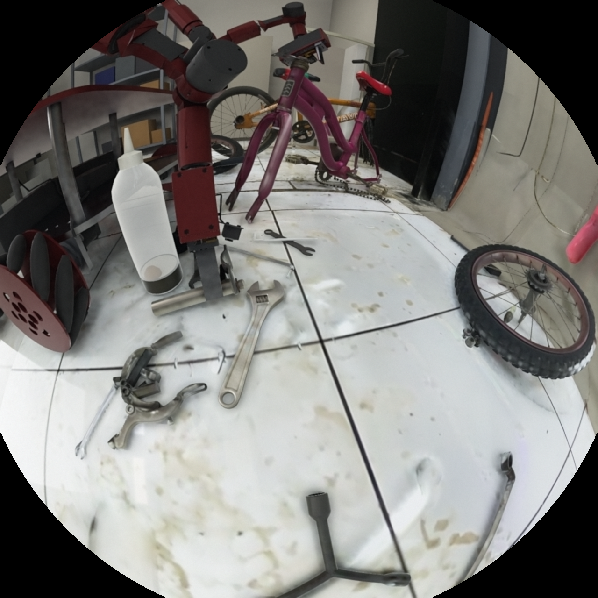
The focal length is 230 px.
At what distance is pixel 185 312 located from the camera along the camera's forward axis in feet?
0.98

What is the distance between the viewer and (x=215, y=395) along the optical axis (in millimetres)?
221

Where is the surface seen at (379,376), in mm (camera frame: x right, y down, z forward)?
(99, 96, 254)

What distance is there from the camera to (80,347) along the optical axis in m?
0.23

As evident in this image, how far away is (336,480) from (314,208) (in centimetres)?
60.1

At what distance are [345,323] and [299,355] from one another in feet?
0.28

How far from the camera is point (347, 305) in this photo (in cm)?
33.6

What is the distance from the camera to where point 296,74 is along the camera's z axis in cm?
32.5

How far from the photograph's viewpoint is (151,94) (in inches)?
9.40

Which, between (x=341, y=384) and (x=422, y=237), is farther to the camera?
(x=422, y=237)

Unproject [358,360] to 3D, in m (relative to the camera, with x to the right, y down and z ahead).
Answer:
(0.074, 0.077, 0.270)

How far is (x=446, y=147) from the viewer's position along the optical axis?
25.65 inches

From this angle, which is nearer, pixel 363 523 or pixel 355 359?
pixel 363 523

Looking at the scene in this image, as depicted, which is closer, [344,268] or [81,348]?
[81,348]

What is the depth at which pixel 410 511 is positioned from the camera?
136mm

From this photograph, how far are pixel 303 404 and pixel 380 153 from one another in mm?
1582

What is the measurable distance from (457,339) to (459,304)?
0.318 feet
